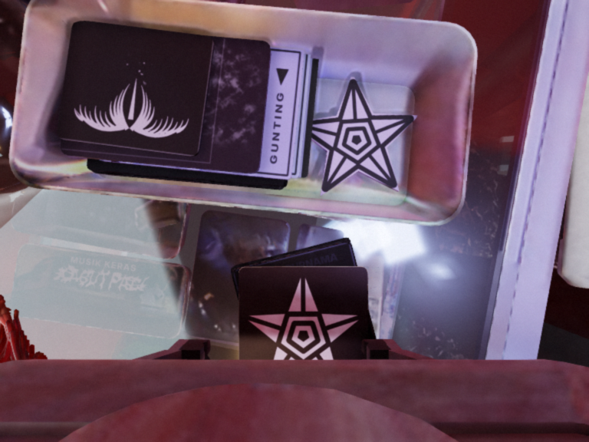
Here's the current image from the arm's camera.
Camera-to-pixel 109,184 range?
15.8 centimeters

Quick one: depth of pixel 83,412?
7.7 centimeters

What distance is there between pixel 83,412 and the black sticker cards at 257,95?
13.5 centimeters

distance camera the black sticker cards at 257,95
15.4 centimeters

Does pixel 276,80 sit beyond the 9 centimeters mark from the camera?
yep

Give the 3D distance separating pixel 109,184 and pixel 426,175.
15.7 centimeters

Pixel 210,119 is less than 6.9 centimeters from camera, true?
nope

